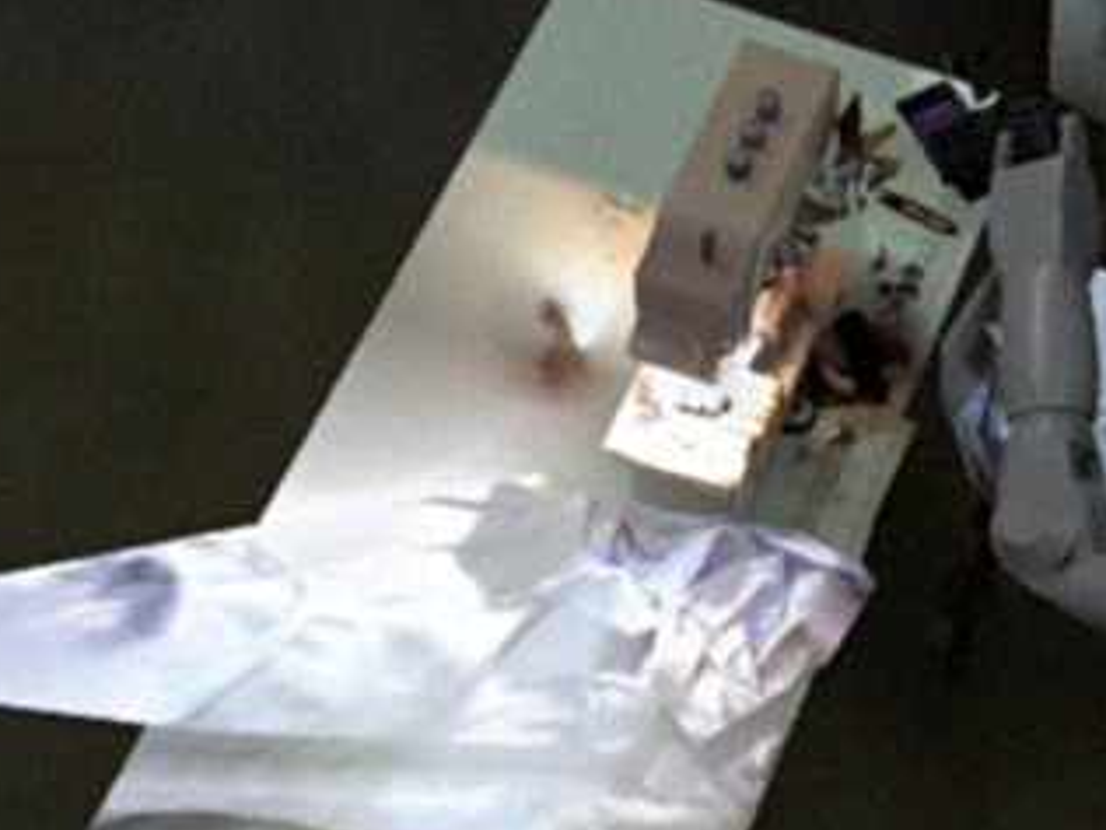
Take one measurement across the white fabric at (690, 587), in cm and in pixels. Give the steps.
True size ~ 30.0 cm
Edge pixels: (574, 503), (807, 673)
Size in the image = sqrt((807 - 574)**2 + (673 - 503)**2) = 288 px
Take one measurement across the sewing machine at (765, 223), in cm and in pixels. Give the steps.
True size ~ 44.5 cm
Edge pixels: (680, 483), (818, 63)
Size in the image = sqrt((818 - 680)**2 + (483 - 63)**2) = 442 px
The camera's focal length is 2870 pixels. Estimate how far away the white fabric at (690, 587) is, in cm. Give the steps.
Depth = focal length * true size / size in the image = 2870 * 30.0 / 288 = 299.0 cm
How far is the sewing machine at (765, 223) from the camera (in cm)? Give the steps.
Depth = focal length * true size / size in the image = 2870 * 44.5 / 442 = 288.9 cm
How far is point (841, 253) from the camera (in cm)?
311.9
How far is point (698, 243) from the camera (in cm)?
276.1
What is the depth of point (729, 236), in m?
2.77
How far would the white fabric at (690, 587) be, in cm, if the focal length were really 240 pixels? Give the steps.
Depth = focal length * true size / size in the image = 240 * 30.0 / 288 = 25.0 cm
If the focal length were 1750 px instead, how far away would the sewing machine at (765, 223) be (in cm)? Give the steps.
Depth = focal length * true size / size in the image = 1750 * 44.5 / 442 = 176.2 cm
